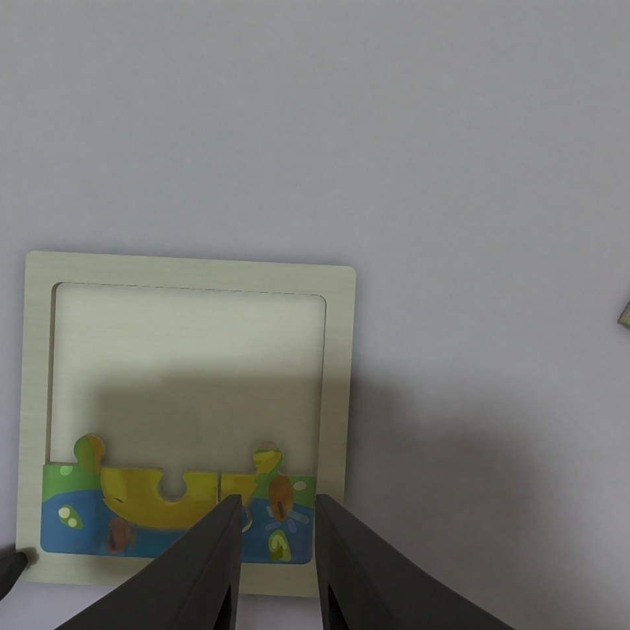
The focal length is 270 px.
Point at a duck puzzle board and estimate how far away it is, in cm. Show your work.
Location: (275, 364)
Edge pixels: (20, 416), (347, 432)
Apparent size = √((347 − 20)² + (432 − 416)²) = 327 px
Real size ≈ 10.7 cm
Depth = focal length × real size ÷ apparent size = 270 × 10.7 ÷ 327 = 8.8 cm
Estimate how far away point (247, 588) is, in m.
0.090
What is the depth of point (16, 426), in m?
0.094
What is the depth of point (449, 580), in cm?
9.4
